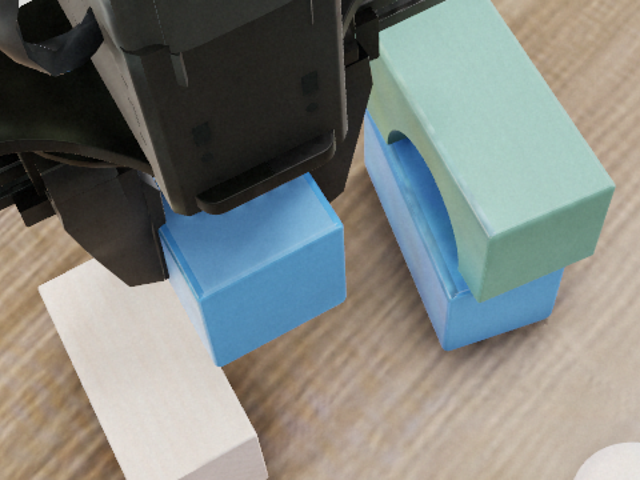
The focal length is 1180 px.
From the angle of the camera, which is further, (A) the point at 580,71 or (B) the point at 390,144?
(A) the point at 580,71

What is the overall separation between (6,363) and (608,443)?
0.498 feet

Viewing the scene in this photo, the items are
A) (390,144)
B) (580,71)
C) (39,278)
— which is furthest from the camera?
(580,71)

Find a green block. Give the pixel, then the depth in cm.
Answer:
[554,194], 24.8 cm

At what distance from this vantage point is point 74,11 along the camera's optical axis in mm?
167

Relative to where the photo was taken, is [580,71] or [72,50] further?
[580,71]

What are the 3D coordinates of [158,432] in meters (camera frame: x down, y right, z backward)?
(0.042, -0.036, -0.259)

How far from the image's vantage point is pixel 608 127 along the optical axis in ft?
1.075

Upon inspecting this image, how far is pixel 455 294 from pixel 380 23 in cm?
8.3

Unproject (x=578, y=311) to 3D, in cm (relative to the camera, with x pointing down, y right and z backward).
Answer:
(1.8, 6.5, -30.1)

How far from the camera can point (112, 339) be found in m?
0.271

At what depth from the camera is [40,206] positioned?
19.5cm

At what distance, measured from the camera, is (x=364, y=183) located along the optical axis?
1.061ft

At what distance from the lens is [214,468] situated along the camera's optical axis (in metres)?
0.259

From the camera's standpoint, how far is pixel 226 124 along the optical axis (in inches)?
6.09

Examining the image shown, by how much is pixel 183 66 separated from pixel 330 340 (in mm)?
168

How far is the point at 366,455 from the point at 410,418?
1.4cm

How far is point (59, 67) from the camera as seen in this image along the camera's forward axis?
141 millimetres
